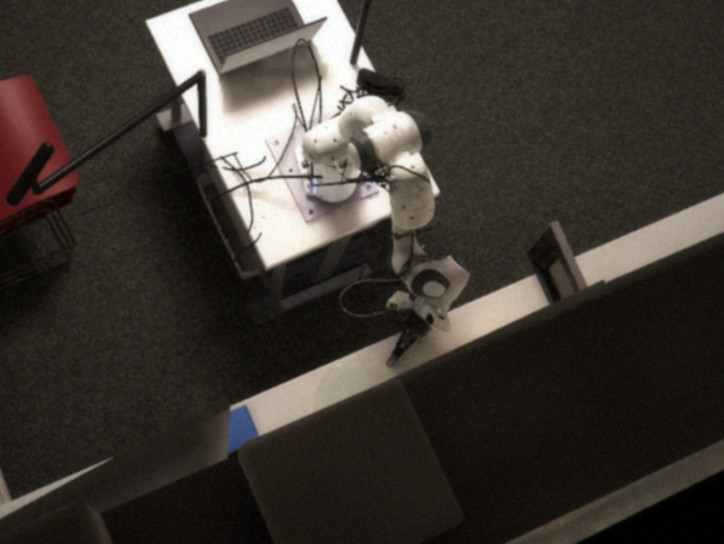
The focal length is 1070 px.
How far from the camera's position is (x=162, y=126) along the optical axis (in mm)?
4020

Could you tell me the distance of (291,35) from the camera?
10.630 ft

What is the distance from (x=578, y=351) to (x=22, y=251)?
9.067 feet

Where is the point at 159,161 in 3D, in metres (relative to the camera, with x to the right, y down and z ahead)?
(-0.773, -0.420, 4.070)

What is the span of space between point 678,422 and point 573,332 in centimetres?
20.2

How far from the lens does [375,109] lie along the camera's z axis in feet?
8.790

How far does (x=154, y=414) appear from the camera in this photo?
12.386 ft

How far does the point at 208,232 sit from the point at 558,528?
2.778 meters

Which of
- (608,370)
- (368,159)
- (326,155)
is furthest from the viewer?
(326,155)

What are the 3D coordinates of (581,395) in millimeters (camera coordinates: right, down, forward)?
(327, 184, 1609)

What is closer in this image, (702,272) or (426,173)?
(702,272)

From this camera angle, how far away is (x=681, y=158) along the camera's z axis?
4.354m

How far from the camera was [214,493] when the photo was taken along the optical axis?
1497 millimetres

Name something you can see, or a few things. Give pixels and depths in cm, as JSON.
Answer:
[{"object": "dark panel", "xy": [551, 309], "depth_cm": 165.9}, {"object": "laptop", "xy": [217, 27], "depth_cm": 340.1}]

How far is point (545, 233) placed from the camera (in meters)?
2.973

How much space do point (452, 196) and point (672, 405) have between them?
260.4cm

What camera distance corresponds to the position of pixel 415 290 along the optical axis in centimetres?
281.5

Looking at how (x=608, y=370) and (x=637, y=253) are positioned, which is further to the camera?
(x=637, y=253)
